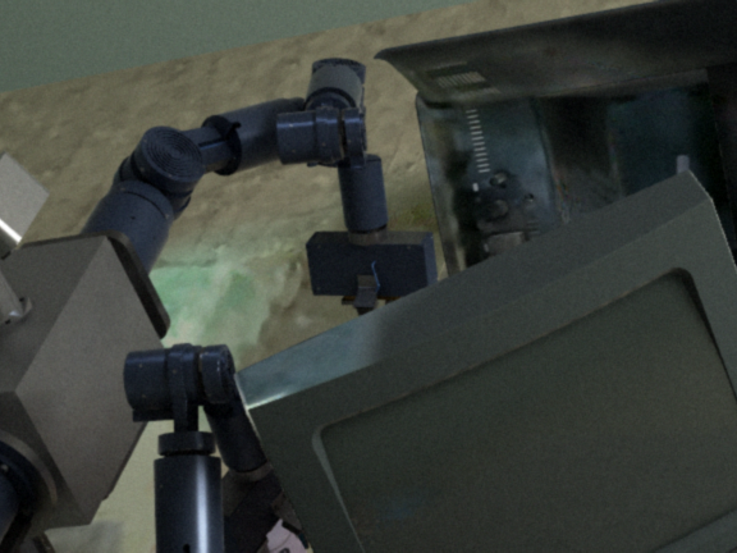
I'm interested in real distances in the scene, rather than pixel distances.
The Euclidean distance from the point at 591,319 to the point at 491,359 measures 0.1 m.
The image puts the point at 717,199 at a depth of 3.4 m.
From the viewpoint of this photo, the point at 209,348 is 2.6 m away.
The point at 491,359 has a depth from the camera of 2.5 m.
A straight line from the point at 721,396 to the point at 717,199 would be 0.8 m long.
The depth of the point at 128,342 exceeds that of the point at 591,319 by 0.4 m.
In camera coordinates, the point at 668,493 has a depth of 2.6 m.
